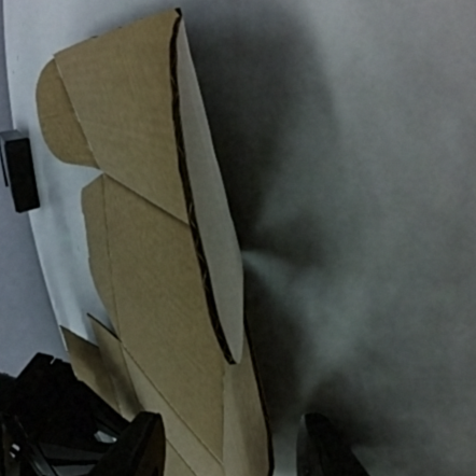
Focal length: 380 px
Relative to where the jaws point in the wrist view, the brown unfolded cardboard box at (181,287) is 1.6 cm up.
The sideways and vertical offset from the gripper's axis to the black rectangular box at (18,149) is 22.8 cm to the left and 1.6 cm up.
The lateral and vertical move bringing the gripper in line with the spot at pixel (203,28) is 0.8 cm to the left and 9.5 cm up.
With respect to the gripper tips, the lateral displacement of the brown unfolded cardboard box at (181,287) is 1.8 cm to the left.
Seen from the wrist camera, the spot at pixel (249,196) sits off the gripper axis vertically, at 5.6 cm up.
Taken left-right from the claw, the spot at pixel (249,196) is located 0.3 cm to the right.
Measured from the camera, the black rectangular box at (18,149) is 35.3 cm away.
